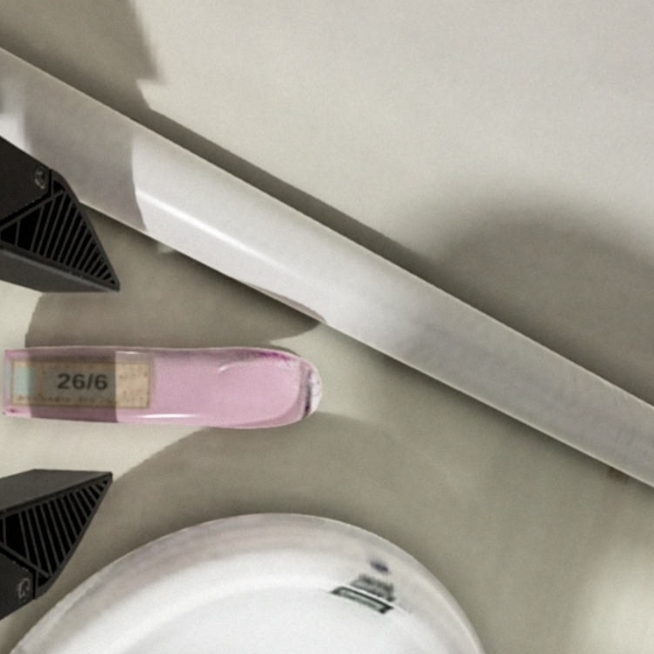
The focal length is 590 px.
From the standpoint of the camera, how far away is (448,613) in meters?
0.218

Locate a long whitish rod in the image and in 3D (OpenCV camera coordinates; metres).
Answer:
(238, 236), at (-0.032, -0.032, 0.215)

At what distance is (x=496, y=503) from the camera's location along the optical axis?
0.283 metres

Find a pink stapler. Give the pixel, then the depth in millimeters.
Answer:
(216, 387), 193 millimeters

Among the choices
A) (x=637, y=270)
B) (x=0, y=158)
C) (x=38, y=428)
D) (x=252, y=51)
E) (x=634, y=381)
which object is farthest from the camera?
(x=634, y=381)

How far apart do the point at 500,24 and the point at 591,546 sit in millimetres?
256

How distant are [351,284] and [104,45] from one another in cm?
11.7

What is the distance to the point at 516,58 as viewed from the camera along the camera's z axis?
0.163 m

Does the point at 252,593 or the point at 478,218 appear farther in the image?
the point at 478,218

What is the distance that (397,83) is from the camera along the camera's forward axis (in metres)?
0.187

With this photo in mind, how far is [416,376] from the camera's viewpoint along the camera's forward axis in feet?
0.897

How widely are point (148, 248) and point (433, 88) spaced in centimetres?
12.3

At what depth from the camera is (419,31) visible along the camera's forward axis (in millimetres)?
163

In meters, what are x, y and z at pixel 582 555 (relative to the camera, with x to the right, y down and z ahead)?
(0.130, 0.116, 0.298)

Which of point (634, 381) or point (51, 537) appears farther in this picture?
point (634, 381)

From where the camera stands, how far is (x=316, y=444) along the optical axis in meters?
0.254

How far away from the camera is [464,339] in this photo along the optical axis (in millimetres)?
243

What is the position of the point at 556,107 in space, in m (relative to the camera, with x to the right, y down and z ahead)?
(0.066, -0.063, 0.177)

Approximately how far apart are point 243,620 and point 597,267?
191mm
